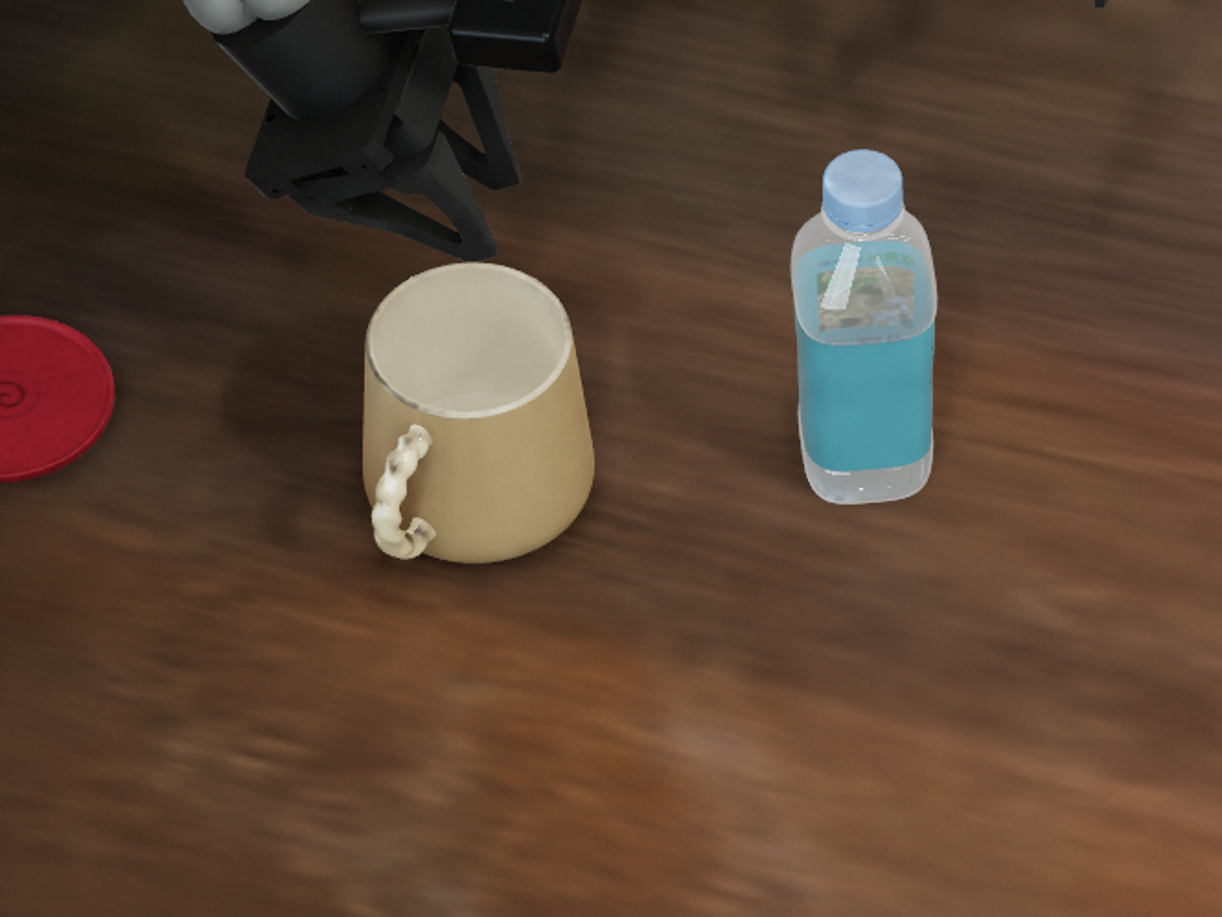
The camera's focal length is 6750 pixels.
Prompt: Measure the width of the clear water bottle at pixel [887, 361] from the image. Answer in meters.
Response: 0.05 metres

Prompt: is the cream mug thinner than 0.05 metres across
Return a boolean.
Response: False

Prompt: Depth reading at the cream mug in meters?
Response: 2.64 metres

